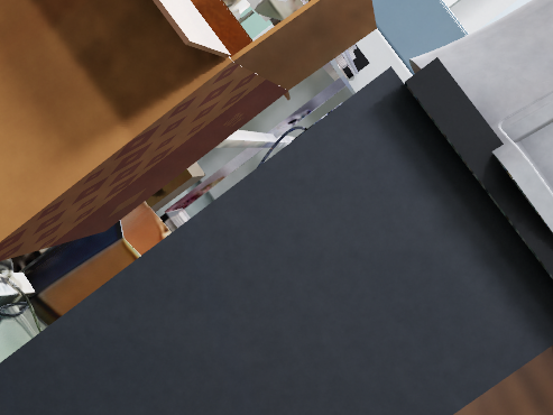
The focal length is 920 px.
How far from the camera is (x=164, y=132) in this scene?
2.465 feet

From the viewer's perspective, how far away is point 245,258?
41.8 cm

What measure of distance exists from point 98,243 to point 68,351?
168.8 centimetres

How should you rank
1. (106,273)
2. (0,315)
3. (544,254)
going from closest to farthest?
(544,254), (0,315), (106,273)

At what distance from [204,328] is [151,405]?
1.74 inches

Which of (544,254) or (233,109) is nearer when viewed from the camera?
(544,254)

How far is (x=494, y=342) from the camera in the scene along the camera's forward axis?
40.7 centimetres

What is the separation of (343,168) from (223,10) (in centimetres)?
65.4

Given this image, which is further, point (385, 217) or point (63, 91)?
point (63, 91)

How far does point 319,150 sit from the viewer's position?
1.348 feet

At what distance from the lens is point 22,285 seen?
6.658ft

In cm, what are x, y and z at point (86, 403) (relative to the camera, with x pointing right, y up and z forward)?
(-8.8, -9.1, 43.2)

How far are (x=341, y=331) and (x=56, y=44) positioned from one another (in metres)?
0.382

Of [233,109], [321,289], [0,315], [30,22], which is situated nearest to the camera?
[321,289]

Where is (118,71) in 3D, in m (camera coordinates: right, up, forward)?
(-0.118, 0.102, 0.686)

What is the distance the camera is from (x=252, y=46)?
0.675 metres

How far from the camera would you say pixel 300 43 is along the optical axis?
0.784 metres

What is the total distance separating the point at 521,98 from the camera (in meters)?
0.400

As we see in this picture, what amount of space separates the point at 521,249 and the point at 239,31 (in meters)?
0.674

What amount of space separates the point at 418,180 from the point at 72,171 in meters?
0.362

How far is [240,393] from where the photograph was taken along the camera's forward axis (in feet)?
1.387

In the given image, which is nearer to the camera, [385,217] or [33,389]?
[385,217]

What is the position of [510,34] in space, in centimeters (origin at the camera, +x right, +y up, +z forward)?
(11.0, 8.1, 43.0)
